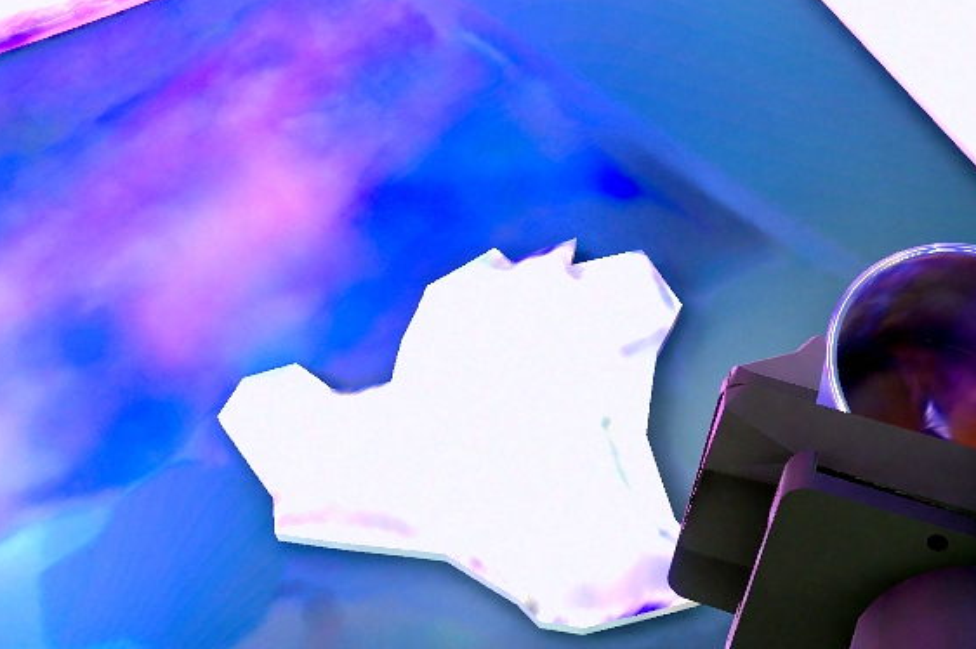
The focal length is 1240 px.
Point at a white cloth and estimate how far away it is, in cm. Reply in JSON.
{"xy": [553, 464], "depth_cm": 41.9}
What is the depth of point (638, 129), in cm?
49.0
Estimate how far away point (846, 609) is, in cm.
25.8
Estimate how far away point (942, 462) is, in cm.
25.9
